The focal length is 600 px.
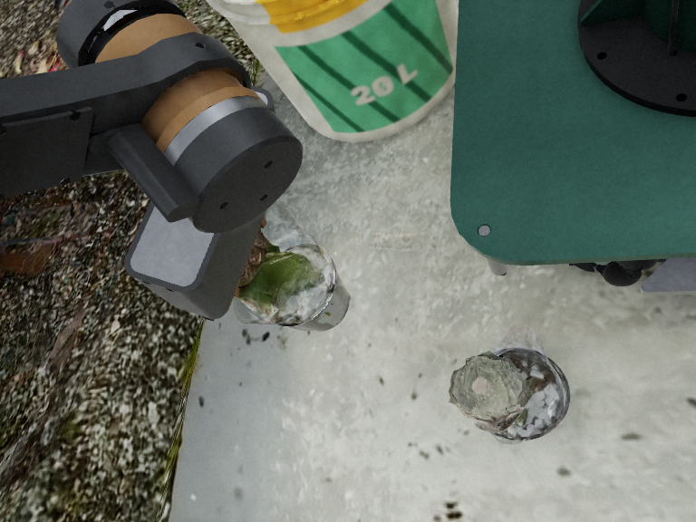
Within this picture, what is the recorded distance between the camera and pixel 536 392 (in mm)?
657

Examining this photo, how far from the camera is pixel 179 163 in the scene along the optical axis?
207mm

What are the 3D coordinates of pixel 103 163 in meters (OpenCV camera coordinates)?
(-0.089, -0.036, 0.217)

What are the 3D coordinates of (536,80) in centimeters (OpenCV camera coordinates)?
(19.1, -18.3, 60.1)

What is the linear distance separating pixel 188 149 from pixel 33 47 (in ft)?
5.181

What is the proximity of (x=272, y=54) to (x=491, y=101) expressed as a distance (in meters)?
0.341

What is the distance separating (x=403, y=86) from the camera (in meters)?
0.869

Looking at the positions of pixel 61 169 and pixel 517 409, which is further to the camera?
pixel 517 409

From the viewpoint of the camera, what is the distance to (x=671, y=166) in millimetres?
515

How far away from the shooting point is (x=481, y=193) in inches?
22.59

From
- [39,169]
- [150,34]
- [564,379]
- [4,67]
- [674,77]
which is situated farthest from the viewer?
[4,67]

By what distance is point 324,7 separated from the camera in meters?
0.703

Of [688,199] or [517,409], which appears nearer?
[688,199]

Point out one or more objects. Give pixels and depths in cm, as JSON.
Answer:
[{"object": "potted plant", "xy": [508, 379], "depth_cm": 55.9}]

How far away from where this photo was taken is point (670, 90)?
532 mm

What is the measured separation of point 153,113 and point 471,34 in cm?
52.7

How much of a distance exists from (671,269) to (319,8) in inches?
18.87

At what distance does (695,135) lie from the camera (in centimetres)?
51.8
